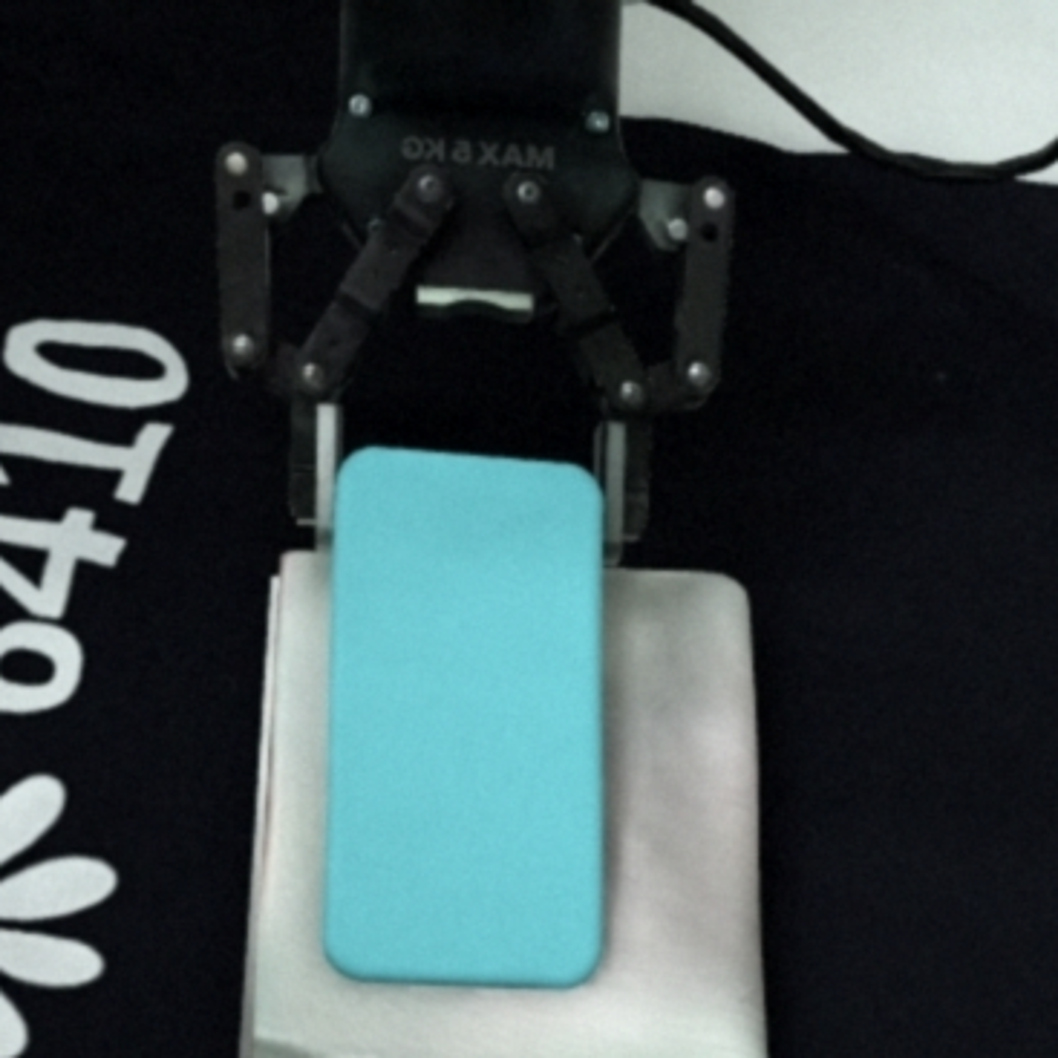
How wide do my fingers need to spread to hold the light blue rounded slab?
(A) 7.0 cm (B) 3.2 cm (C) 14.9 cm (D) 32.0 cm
A
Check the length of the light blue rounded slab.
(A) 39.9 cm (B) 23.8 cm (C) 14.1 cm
C
